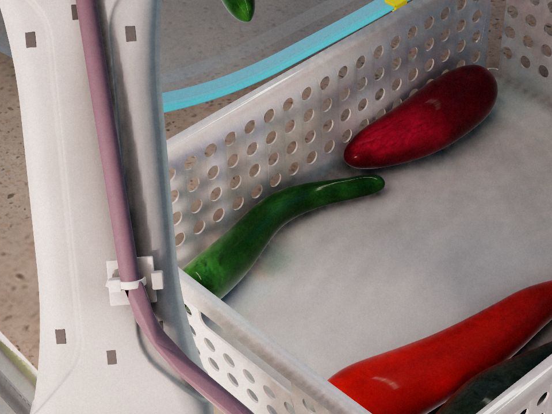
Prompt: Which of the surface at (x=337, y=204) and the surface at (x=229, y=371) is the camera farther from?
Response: The surface at (x=337, y=204)

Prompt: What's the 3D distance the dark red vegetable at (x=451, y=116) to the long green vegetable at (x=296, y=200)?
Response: 11.1cm

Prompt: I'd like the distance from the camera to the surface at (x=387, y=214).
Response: 82.6cm

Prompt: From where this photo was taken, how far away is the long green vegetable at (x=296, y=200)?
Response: 81.6cm

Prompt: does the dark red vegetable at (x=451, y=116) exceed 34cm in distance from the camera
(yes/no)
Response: Yes

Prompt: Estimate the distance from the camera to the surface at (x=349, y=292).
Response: 77.8cm

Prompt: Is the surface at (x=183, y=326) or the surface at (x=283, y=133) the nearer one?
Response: The surface at (x=183, y=326)

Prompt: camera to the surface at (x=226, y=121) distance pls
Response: 77.0cm

